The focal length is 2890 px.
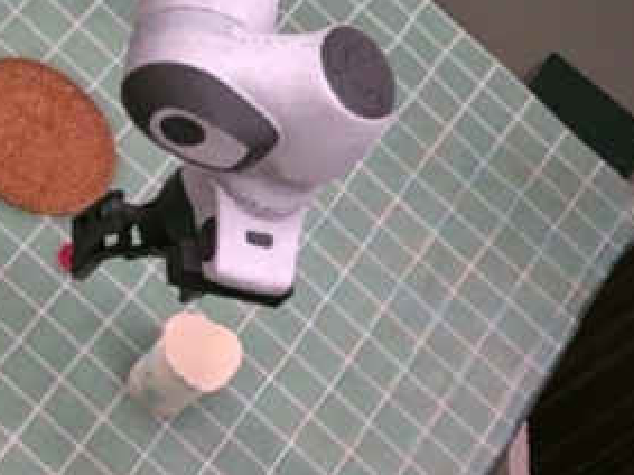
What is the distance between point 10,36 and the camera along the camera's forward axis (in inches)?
100.20

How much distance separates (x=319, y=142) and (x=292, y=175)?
43 millimetres

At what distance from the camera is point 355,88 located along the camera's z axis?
6.352 ft

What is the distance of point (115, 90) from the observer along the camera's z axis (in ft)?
8.472

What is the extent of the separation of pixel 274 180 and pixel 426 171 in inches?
29.82

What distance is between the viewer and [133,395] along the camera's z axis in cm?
244.0

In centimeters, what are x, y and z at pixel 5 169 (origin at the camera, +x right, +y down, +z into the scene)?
(-26.7, -5.9, 246.9)

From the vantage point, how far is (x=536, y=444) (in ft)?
11.648

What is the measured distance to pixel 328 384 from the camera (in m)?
2.561

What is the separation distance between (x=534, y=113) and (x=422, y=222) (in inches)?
8.48

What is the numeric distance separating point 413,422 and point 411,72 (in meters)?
0.378

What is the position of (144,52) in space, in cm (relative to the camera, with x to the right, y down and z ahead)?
(-11.6, -12.4, 193.6)

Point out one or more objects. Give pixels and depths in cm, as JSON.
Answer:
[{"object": "brown woven round coaster", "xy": [34, 110], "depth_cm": 251.4}, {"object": "white paper cup", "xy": [198, 350], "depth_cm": 245.0}]

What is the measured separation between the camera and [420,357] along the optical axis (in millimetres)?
2634

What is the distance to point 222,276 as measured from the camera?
2014mm
